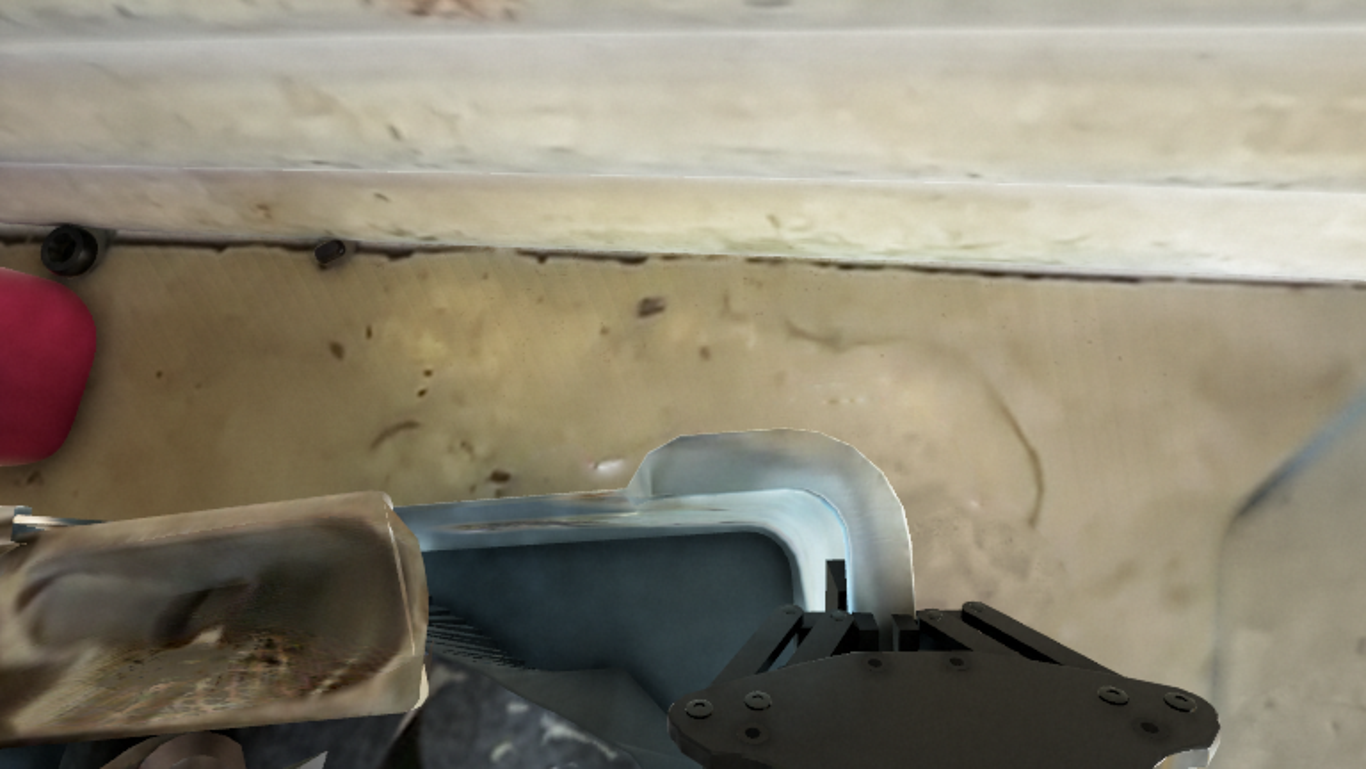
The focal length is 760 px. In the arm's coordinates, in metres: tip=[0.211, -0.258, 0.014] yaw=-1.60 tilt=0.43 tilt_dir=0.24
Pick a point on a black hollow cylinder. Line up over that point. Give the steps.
Black hollow cylinder: pixel (64, 269)
Where the gripper would land: (836, 568)
Offset right in the image ≈ -0.349 m
Offset up in the image ≈ 0.140 m
Image right, in the arm's axes = (cos(yaw), sin(yaw)) = (cos(-1.60), sin(-1.60)) = (-0.029, -1.000)
Image up, in the arm's axes = (-sin(yaw), cos(yaw)) = (1.000, -0.029)
Move = offset right × image right + offset up × image up = -0.349 × (-0.029, -1.000) + 0.140 × (1.000, -0.029) = (0.150, 0.345) m
New position = tip + move = (0.211, -0.258) + (0.150, 0.345) = (0.361, 0.087) m
Length of the move = √(0.150² + 0.345²) = 0.376 m
Lined up before the move (within 0.02 m)? 0.376 ≥ 0.02, so no
